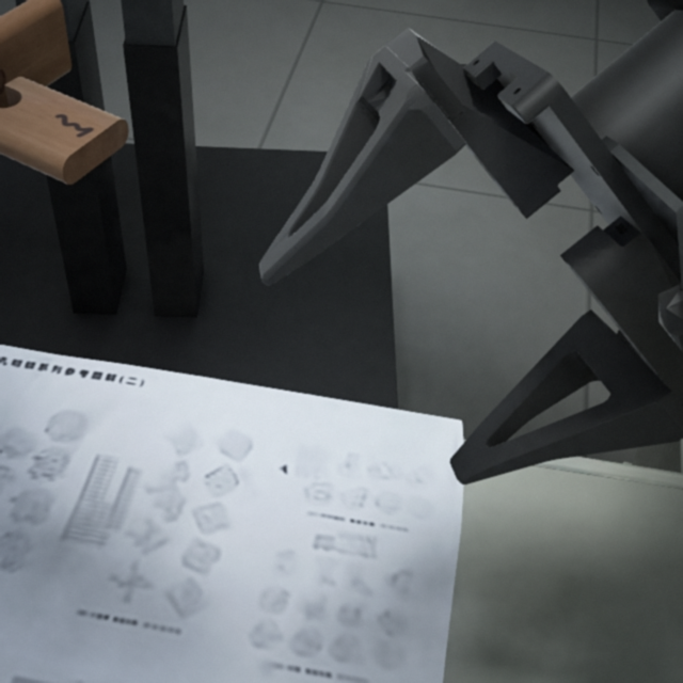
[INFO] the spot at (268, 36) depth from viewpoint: 211 centimeters.
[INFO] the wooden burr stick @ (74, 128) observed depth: 29 centimeters.
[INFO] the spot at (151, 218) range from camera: 108 centimeters.
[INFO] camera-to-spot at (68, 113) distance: 30 centimeters.
